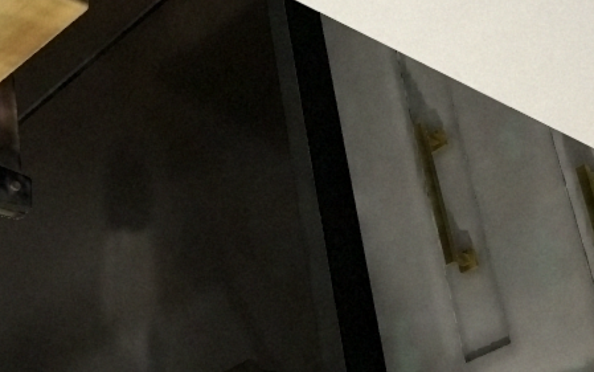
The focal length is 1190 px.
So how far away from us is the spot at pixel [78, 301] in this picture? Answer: About 143 centimetres.
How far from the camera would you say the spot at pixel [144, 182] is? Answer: About 139 centimetres.
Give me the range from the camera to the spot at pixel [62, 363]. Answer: About 142 centimetres.
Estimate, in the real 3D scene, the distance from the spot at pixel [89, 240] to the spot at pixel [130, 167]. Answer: About 11 centimetres.
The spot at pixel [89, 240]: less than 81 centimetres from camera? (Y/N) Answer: N.
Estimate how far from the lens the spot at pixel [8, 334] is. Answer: About 153 centimetres.
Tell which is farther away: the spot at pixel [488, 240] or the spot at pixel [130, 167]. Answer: The spot at pixel [130, 167].
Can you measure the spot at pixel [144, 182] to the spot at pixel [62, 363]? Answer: About 24 centimetres.
